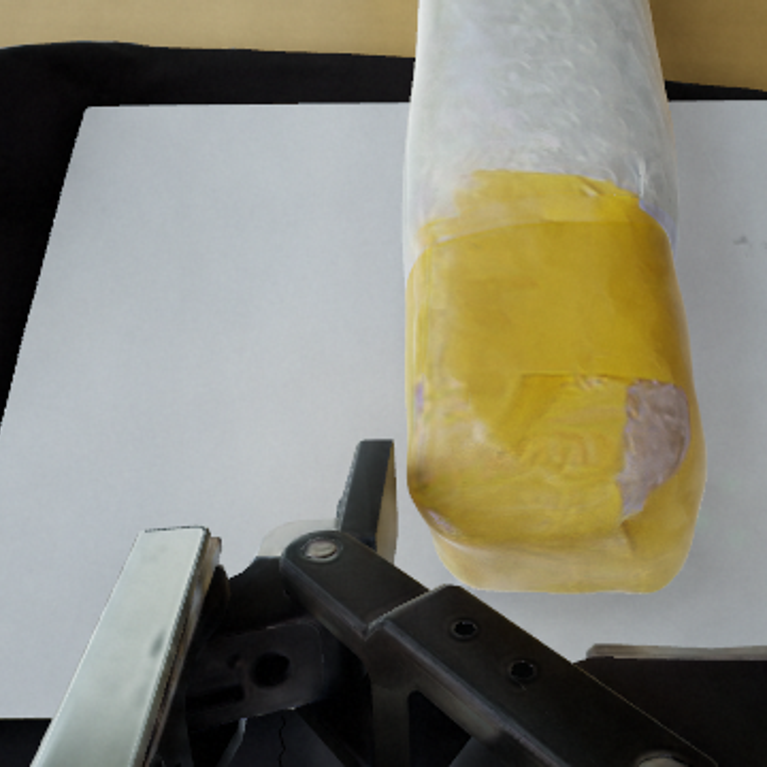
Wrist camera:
Operator: For pixel (126, 403), what's the left/right correction for the gripper?
Robot: left 12.3 centimeters
Operator: Is pixel (667, 627) leftward or rightward of the gripper?
Robot: right
Operator: How big a vertical shift, in the gripper's own frame, aims the gripper at pixel (667, 627)?
Robot: down 5.1 centimeters
Operator: Would pixel (126, 403) remain out ahead of the end effector after it moves 9 centimeters forward?
Robot: nope
Operator: how far forward along the gripper's axis is pixel (667, 627) relative to the finger tips
Robot: about 0.8 centimeters
